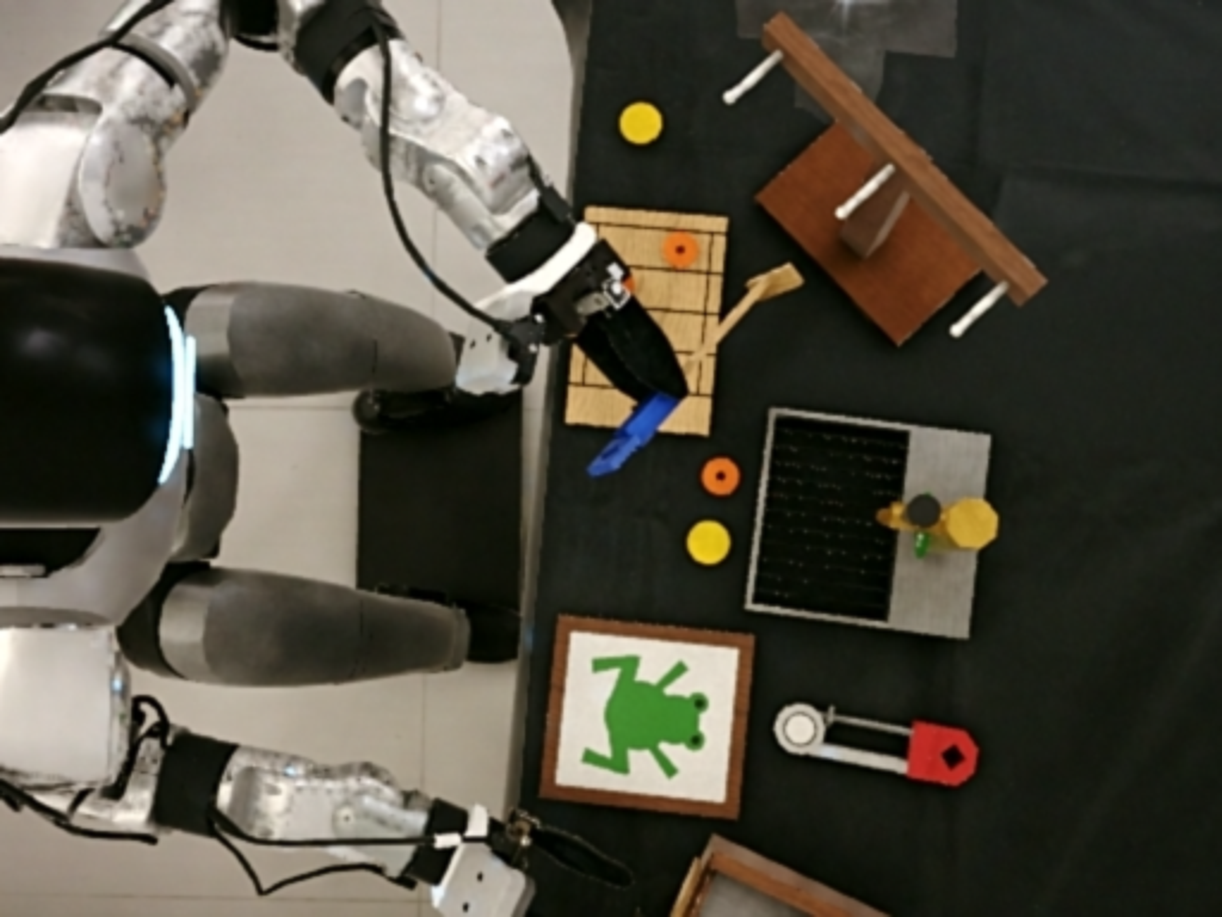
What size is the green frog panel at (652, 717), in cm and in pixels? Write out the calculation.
Physical span: about 14.2 cm
Edges: (549, 706), (746, 727)
Span in the image = sqrt((746 - 549)^2 + (727 - 706)^2) = 198 px
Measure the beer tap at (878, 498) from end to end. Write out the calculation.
Physical span: about 14.4 cm
Edges: (863, 625), (888, 423)
Span in the image = sqrt((888 - 863)^2 + (625 - 423)^2) = 204 px
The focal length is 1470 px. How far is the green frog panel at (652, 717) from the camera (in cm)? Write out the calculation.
Depth = focal length * physical span / span in the image = 1470 * 14.2 / 198 = 105.4 cm
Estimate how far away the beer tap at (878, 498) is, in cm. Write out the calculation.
Depth = focal length * physical span / span in the image = 1470 * 14.4 / 204 = 103.8 cm
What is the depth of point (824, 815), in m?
1.04
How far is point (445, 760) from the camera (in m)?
1.80
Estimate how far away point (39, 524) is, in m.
0.60
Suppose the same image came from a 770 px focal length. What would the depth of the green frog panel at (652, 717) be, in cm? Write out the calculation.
Depth = focal length * physical span / span in the image = 770 * 14.2 / 198 = 55.2 cm
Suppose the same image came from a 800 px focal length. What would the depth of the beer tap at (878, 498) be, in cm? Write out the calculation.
Depth = focal length * physical span / span in the image = 800 * 14.4 / 204 = 56.5 cm
